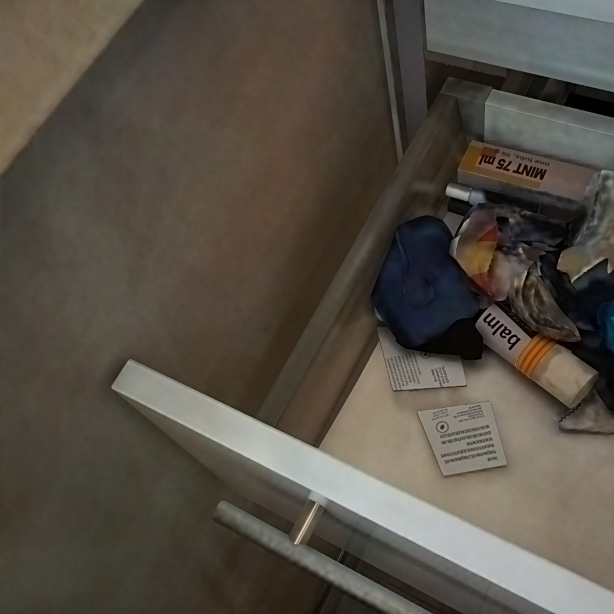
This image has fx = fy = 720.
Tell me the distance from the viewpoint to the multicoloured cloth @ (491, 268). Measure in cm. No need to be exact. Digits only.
53

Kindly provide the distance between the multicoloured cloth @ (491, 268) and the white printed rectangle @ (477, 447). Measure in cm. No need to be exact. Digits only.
13

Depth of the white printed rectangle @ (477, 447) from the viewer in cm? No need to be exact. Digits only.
51

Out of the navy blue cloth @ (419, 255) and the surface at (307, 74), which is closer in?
surface at (307, 74)

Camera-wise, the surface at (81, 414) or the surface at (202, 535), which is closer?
surface at (81, 414)

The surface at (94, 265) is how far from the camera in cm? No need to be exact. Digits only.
34

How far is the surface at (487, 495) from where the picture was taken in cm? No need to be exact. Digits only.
49

